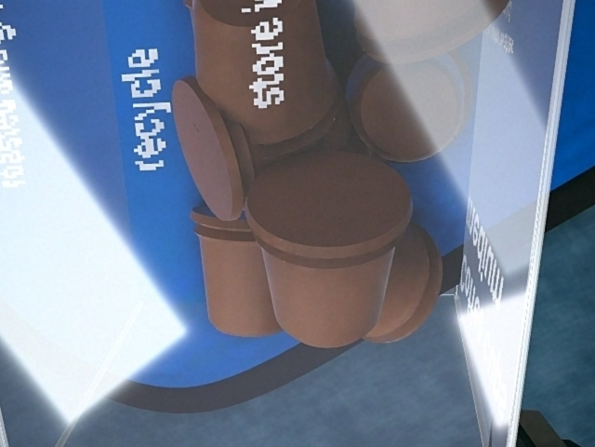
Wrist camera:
Question: Which way should the end effector shift to line up with point (594, 280), left or right?
Answer: right

Question: what's the forward distance to point (549, 356) from the fingertips along the gripper's pointing direction
In cm, please. No need to be exact. Number only.
Answer: 6

Question: Quick one: lateral offset from the jaws to point (549, 356) (cm)? No need to be exact. Number only. Use signs: + is right.
Answer: 7

